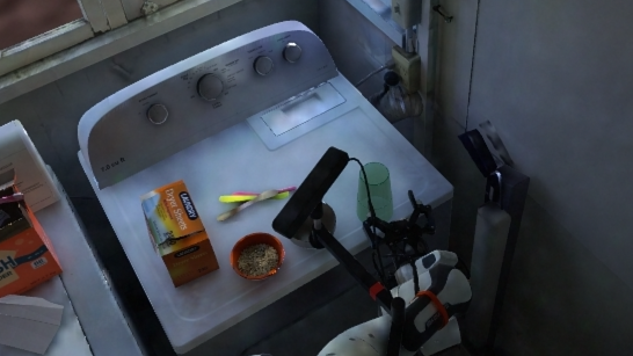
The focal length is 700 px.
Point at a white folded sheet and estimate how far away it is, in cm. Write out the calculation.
Pixel: (44, 320)
Endpoints: (15, 346), (28, 297)
Span in pixels = √((28 - 15)² + (346 - 297)²) = 51 px
Actual span ≈ 10.9 cm
Depth = focal length × actual span / span in pixels = 700 × 10.9 / 51 = 149.6 cm
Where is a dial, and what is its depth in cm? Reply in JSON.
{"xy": [204, 84], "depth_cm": 179.6}
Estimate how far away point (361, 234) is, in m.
1.596
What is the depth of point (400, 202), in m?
1.652
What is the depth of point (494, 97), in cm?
164.4
